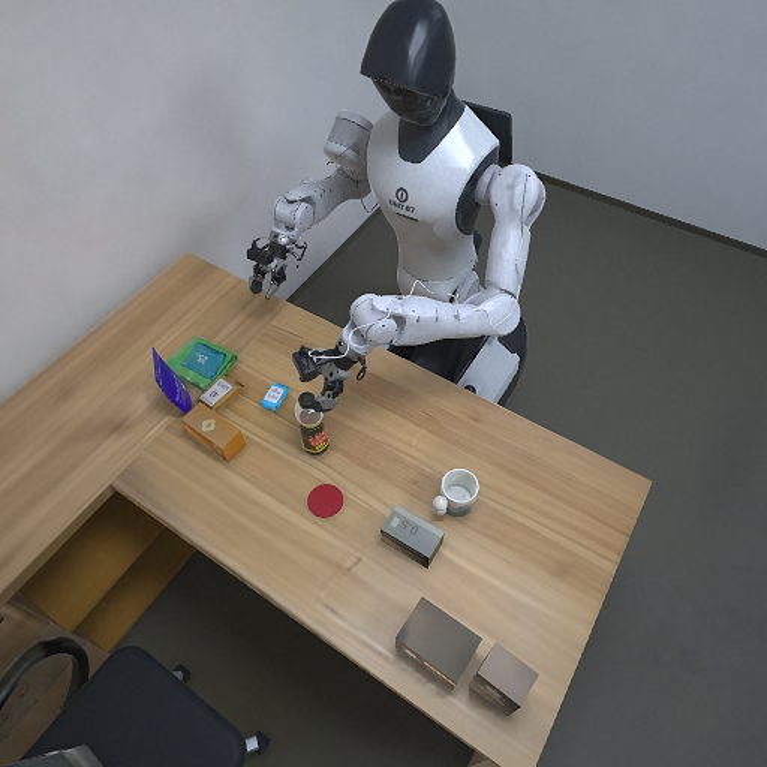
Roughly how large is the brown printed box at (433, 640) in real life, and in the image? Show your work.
Real size ≈ 14.7 cm
Edges: (406, 621), (467, 664)
Size in pixels = sqrt((467 - 406)^2 + (664 - 621)^2) = 75 px
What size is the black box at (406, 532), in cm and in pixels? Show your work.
Real size ≈ 13.7 cm
Edges: (386, 520), (437, 551)
Size in pixels = sqrt((437 - 386)^2 + (551 - 520)^2) = 60 px
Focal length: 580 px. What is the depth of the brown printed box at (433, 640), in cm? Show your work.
Distance from the camera = focal length * real size / size in pixels = 580 * 14.7 / 75 = 113.7 cm
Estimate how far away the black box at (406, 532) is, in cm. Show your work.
Distance from the camera = focal length * real size / size in pixels = 580 * 13.7 / 60 = 132.4 cm
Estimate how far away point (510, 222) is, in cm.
135.1
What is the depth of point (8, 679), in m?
1.367
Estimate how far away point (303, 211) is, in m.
1.605
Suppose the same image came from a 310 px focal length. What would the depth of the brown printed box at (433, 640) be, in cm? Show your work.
Distance from the camera = focal length * real size / size in pixels = 310 * 14.7 / 75 = 60.8 cm
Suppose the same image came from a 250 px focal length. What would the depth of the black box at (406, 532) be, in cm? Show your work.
Distance from the camera = focal length * real size / size in pixels = 250 * 13.7 / 60 = 57.1 cm
